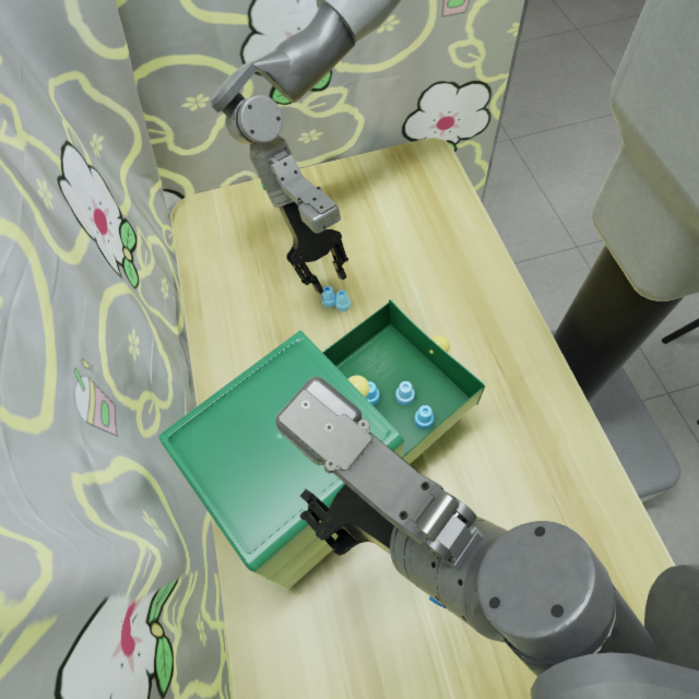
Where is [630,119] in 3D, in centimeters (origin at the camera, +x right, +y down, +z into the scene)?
(30.6, -25.0, 56.2)

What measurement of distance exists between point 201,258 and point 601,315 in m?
0.72

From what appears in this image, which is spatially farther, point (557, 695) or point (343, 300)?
point (343, 300)

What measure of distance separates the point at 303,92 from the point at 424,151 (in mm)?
465

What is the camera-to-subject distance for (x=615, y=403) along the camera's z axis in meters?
1.32

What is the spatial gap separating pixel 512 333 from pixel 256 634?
60.6 centimetres

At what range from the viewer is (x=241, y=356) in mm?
896

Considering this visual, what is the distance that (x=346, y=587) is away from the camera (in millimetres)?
713

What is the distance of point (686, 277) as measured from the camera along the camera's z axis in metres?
0.61

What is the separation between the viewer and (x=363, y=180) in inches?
42.38

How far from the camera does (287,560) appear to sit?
58.9cm

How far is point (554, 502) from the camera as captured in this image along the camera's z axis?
0.75 m

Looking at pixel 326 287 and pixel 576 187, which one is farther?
pixel 576 187

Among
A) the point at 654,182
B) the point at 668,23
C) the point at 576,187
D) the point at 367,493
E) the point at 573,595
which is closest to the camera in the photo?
the point at 573,595

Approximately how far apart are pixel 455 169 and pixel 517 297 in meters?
0.33

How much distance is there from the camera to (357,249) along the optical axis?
991mm

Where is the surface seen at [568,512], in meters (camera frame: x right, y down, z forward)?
(0.314, 0.234, 0.740)

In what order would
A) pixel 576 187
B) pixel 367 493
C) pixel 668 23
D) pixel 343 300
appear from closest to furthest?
pixel 367 493 < pixel 668 23 < pixel 343 300 < pixel 576 187

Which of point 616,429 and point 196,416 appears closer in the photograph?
point 196,416

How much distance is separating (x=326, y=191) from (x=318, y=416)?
842mm

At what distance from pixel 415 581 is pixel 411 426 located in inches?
16.24

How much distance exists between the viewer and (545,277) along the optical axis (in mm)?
1816

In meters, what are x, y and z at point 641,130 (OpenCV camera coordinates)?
(0.311, -0.233, 0.550)
